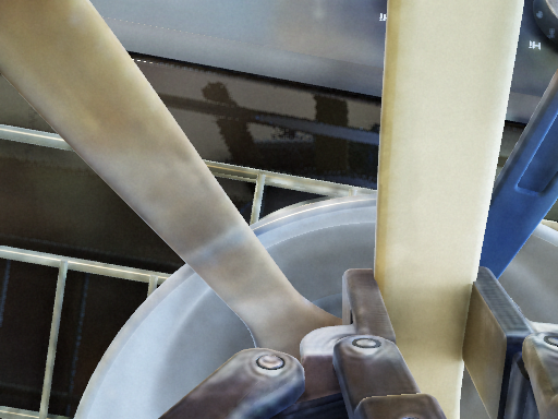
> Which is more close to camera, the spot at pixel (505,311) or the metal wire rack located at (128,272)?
The spot at pixel (505,311), I think.
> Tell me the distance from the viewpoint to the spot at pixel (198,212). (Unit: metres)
The camera is 0.162 m from the spot at pixel (198,212).
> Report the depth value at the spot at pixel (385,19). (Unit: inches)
The camera is 13.2 in from the spot at pixel (385,19).
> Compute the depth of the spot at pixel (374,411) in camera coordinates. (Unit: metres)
The spot at pixel (374,411) sits about 0.098 m away.
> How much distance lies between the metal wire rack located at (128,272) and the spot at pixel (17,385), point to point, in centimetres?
Roughly 8.9 cm.
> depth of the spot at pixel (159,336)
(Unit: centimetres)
The depth is 22.0 cm.
